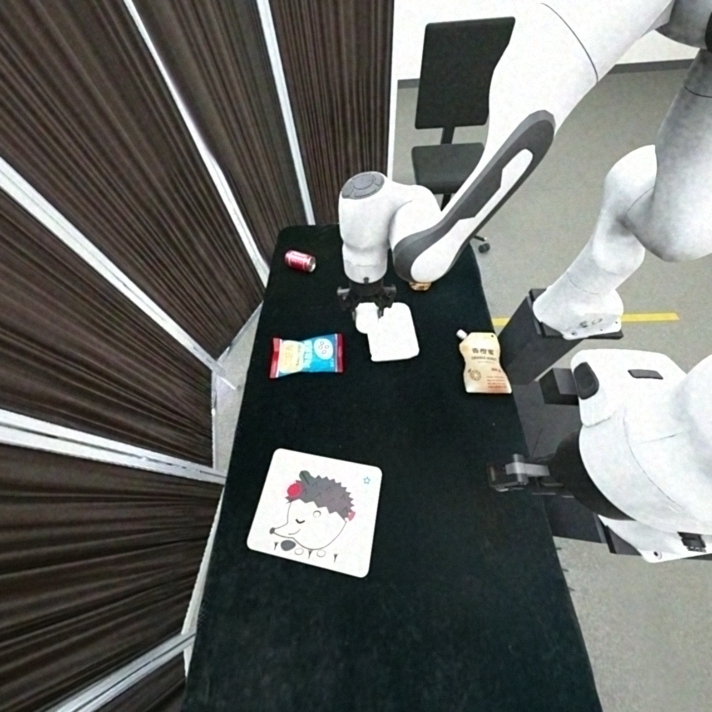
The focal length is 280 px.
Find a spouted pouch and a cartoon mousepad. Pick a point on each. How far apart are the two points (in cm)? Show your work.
Spouted pouch: pixel (480, 369), depth ≈ 72.7 cm
Cartoon mousepad: pixel (337, 527), depth ≈ 59.5 cm
Difference in the image plane ≈ 48.8 cm
Depth difference = 72.7 − 59.5 = 13.2 cm
Straight-line distance = √(difference in the image plane² + depth difference²) = √(48.8² + 13.2²) = 50.6 cm
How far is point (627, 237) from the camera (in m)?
0.597
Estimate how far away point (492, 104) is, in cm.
35.3
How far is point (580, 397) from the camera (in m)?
0.229
